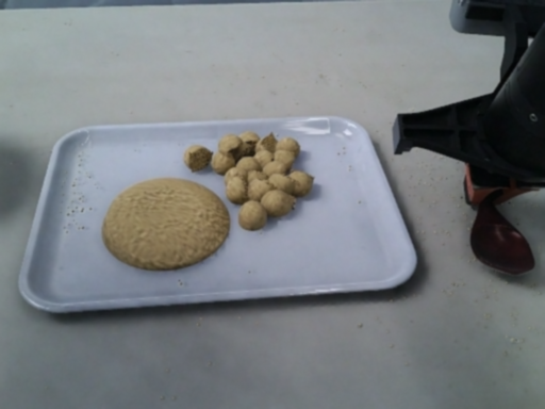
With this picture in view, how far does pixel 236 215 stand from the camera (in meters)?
0.424

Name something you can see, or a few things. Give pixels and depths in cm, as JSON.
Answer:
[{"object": "millet", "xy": [162, 236], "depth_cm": 38.3}]

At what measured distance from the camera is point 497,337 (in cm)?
35.6

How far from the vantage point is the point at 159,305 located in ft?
1.152

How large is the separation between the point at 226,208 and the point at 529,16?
0.235 m

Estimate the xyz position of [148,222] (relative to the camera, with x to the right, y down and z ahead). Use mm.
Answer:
(-84, 12, 390)

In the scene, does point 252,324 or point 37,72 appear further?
point 37,72

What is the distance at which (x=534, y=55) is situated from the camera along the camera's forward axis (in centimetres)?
29.6

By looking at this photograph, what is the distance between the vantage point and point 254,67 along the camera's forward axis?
591 millimetres

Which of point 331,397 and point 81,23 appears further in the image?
point 81,23

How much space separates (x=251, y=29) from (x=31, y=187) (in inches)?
12.80

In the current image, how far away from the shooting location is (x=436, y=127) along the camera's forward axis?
36.3 centimetres

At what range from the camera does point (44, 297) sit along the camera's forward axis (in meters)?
0.359

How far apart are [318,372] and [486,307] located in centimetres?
12.2

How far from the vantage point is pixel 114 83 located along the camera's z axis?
559mm

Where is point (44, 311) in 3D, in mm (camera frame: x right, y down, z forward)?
(-142, 67, 359)

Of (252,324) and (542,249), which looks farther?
(542,249)

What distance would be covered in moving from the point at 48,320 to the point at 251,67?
338 mm
